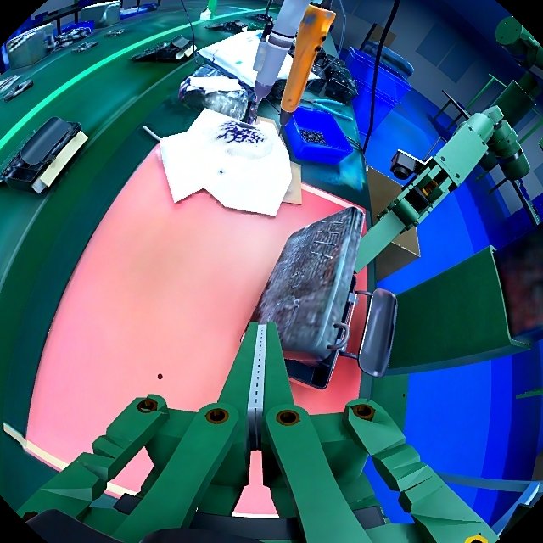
[request] Compare the point at (337,373) with the point at (161,131): which one is closer to the camera?
[reply] The point at (337,373).
[request] How far from the camera would you say the white paper @ (239,171) is? Roughly is fine. Don't use digits.
[reply] Twenty-eight centimetres.
[request] What's the range from the camera to the point at (422,177)? Roughly is fine. Don't use digits.
[reply] Nineteen centimetres.
[request] dist the white paper @ (239,171) to the point at (466,125)? Roughly is fine. Don't use digits.
[reply] Twenty-nine centimetres.
[request] Tell me the distance from the viewpoint to the dark hard case @ (308,335). Roughly is fine. Don't use digits.
[reply] Twelve centimetres.
[request] how far is the dark hard case @ (308,335) from the point at (519,318) in real life
Roughly is fine. Don't use digits.
[reply] Twenty-nine centimetres.
[request] Let me check the distance from the point at (161,131) to the point at (393,392). Roughly is fine. Don't use digits.
[reply] Ninety-six centimetres.
